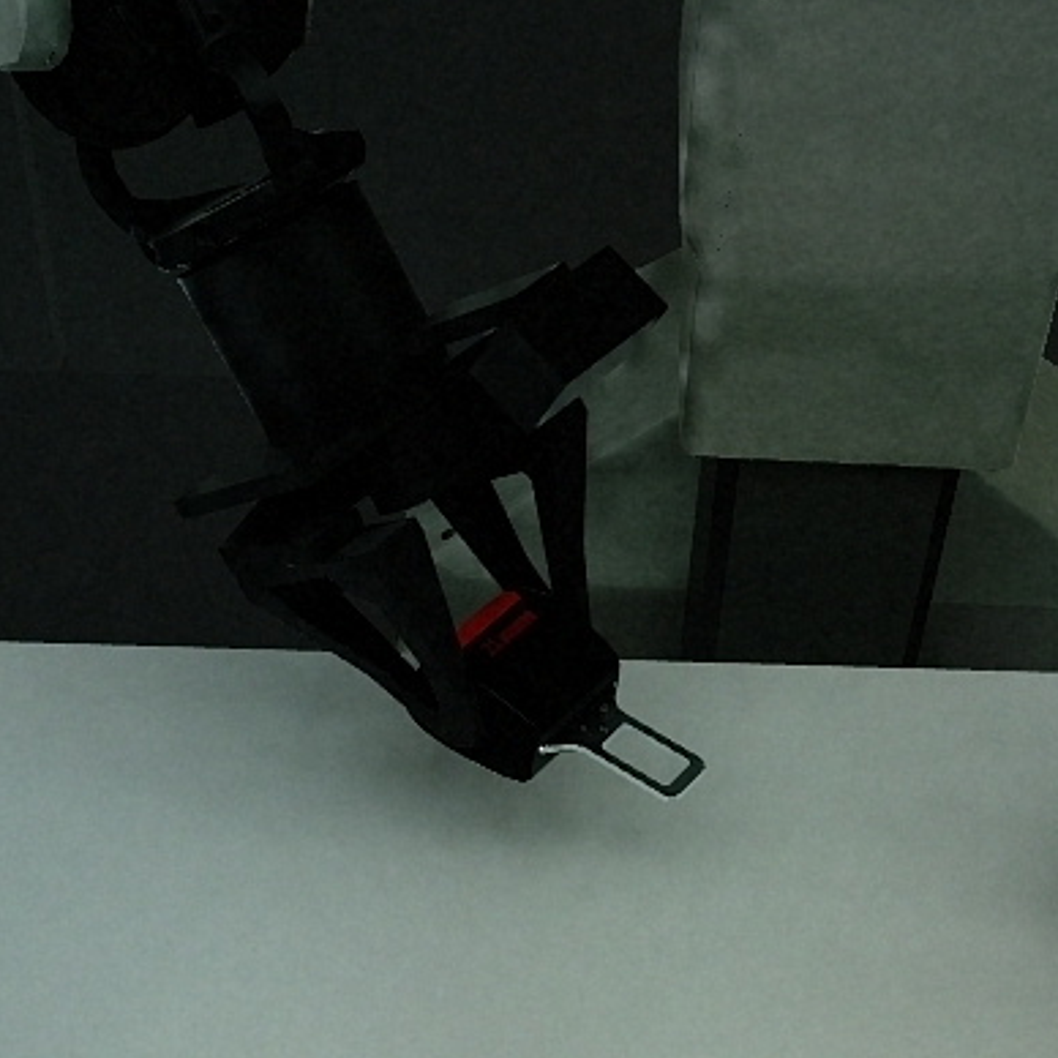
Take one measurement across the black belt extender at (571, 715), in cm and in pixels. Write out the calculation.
True span ≈ 4.5 cm
Opposite edges: (533, 777), (613, 649)
Span in pixels = √((613 − 533)² + (777 − 649)²) = 151 px
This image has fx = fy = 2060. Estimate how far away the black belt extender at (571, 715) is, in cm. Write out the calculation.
Distance = focal length × true span ÷ span in pixels = 2060 × 4.5 ÷ 151 = 61.4 cm
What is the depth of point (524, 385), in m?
0.51
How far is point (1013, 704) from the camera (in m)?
0.71
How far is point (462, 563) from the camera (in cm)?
131.0
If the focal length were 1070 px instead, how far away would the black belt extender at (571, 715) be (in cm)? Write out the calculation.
Distance = focal length × true span ÷ span in pixels = 1070 × 4.5 ÷ 151 = 31.9 cm
